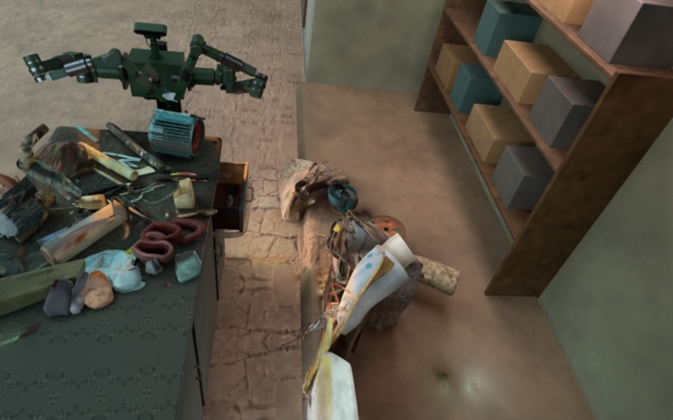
**The dark red coil at 135,247 is how far from pixel 587,133? Roughly is fine. Reply in plain English.**
I get 2.0 m.

**How far does the camera sit from the teal motor housing at 182,130? Roughly is fine. Reply in plain English.**
Looks like 2.0 m.

**Please determine how far apart the pale yellow block at 179,195 and the teal motor housing at 182,130 are. Roughly is fine. Reply in plain English.**
About 0.4 m, straight-line.

**Quick one: depth of the dark red coil at 135,247? Roughly is fine. Reply in plain English.**
About 1.6 m from the camera.

**Roughly how far is pixel 64,272 from the tan cylinder at 61,248 in the actual scene? Roughly is fine. Reply in plain English.**
They're about 0.1 m apart.

**How far away does the pale yellow block at 179,195 sit from the point where this was shot? Roughly is fine. Reply in plain English.**
Roughly 1.8 m from the viewpoint.

